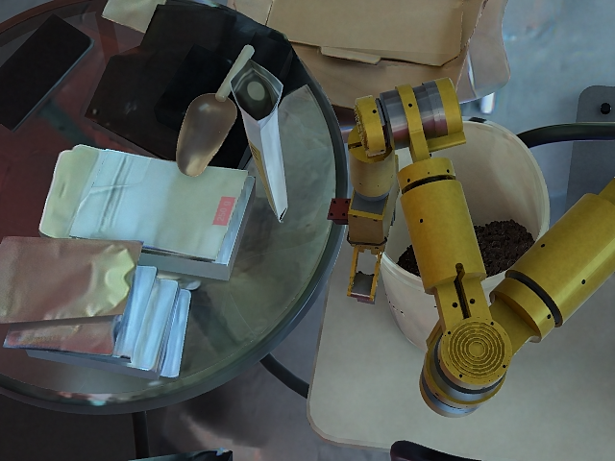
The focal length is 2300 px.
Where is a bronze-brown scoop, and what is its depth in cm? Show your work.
Pixel: (211, 109)
Edge pixels: (196, 98), (235, 119)
Size in pixels = √((235 - 196)² + (119 - 98)²) = 44 px
Actual size ≈ 5.7 cm
Distance from the camera = focal length × actual size / size in pixels = 2300 × 5.7 / 44 = 298.0 cm
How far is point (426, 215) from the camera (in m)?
2.362
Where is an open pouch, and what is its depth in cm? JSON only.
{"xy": [260, 83], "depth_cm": 274.4}
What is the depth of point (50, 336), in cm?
275.5
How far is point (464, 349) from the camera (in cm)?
233.7
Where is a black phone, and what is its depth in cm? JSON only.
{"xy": [40, 74], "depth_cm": 296.9}
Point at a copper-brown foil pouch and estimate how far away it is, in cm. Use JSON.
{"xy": [34, 296], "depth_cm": 277.1}
